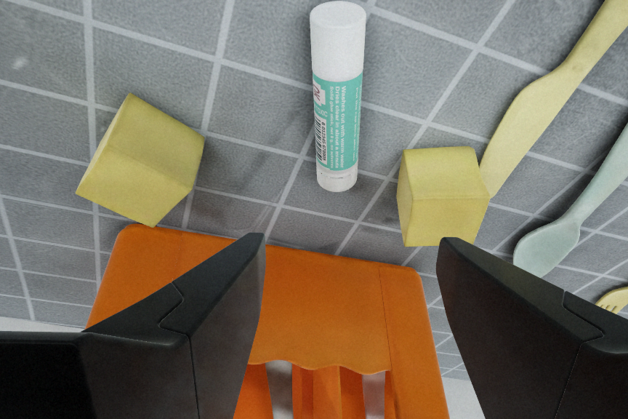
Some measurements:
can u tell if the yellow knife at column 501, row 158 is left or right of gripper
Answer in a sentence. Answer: With respect to the fingers, the yellow knife at column 501, row 158 is located on the right.
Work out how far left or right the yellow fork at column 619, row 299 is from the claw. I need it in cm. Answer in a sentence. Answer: The TCP must translate sideways to align with the yellow fork at column 619, row 299, by 22.0 cm to the right.
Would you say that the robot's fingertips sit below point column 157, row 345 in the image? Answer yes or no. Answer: No.
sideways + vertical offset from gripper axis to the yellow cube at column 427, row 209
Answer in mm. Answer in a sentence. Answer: To center the yellow cube at column 427, row 209 on the tool axis, the gripper moves 41 mm to the right and 22 mm down.
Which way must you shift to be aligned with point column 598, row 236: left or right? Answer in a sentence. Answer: Measured against the claw, point column 598, row 236 lies right.
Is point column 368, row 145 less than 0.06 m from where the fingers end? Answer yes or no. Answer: no
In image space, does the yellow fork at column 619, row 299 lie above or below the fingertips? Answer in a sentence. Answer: The yellow fork at column 619, row 299 appears below the fingertips in the picture.
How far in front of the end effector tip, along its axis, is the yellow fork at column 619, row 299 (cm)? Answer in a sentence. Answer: Along where the gripper points, the separation between its tips and the yellow fork at column 619, row 299 is 17.0 cm.
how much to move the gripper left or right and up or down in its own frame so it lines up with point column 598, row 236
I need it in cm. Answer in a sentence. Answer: Aligning the claw with point column 598, row 236 in the end effector's frame takes 16.7 cm to the right and 6.8 cm down.
